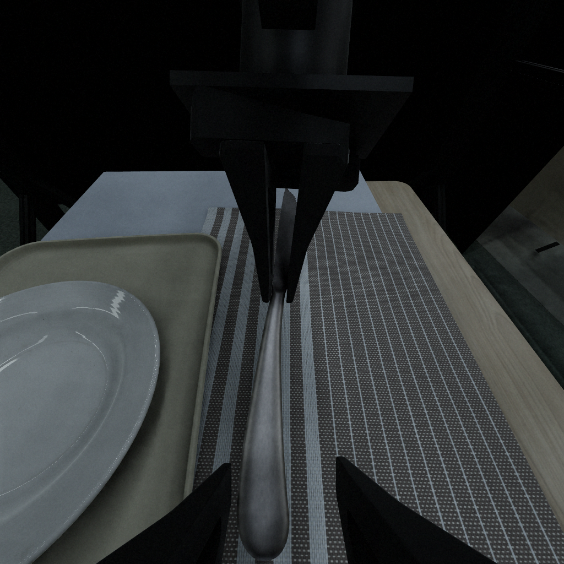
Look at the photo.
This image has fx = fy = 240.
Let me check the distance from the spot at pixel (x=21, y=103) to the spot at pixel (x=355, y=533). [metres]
About 1.961 metres.
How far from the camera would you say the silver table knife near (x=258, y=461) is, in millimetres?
It's 93 millimetres away.
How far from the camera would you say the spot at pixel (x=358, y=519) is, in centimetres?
Estimated at 6.3 centimetres.
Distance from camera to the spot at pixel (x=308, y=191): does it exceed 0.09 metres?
Yes.
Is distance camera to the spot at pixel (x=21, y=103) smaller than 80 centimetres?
No.
